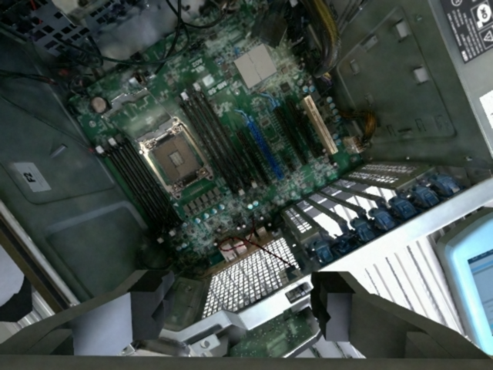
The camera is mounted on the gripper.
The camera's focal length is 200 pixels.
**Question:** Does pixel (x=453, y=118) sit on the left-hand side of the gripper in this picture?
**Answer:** No.

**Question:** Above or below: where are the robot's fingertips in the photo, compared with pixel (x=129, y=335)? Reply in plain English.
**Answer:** In the photo, the robot's fingertips are above pixel (x=129, y=335).

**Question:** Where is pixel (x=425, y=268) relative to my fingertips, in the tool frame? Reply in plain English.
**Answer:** In the end effector's own frame, reaching pixel (x=425, y=268) takes a move of 0.305 m to the right, 0.121 m down and 0.242 m forward.

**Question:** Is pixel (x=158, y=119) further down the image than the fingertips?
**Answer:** No.

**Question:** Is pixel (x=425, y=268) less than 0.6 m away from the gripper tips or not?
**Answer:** Yes.

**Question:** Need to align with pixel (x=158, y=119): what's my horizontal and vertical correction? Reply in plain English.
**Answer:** 0.124 m to the left and 0.119 m up in the gripper's frame.

